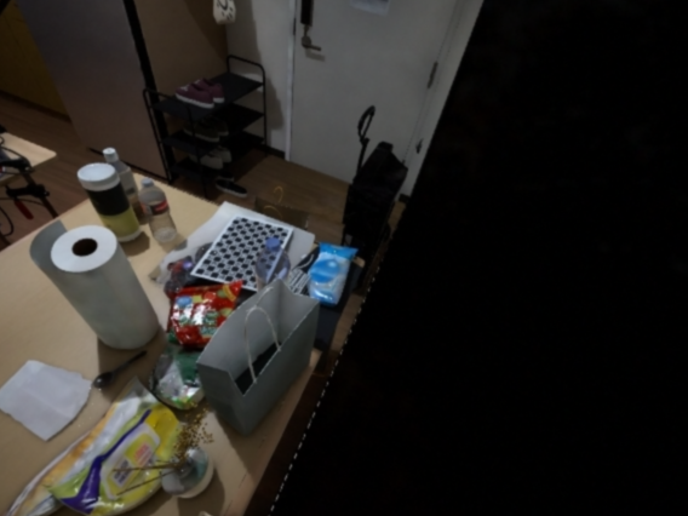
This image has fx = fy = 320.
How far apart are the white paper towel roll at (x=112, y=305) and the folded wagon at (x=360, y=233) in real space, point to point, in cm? Best guess: 107.0cm.
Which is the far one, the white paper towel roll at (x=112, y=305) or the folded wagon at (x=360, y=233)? I think the folded wagon.
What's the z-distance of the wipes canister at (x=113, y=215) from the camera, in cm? About 88.8cm from the camera.
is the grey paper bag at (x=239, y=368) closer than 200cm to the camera yes
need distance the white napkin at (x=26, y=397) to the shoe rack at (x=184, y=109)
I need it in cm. That's roughly 172.3cm.
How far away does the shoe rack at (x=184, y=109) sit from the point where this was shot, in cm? The camera is 190.9cm from the shoe rack at (x=184, y=109).
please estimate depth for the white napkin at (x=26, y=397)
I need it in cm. It's about 65.1cm away.
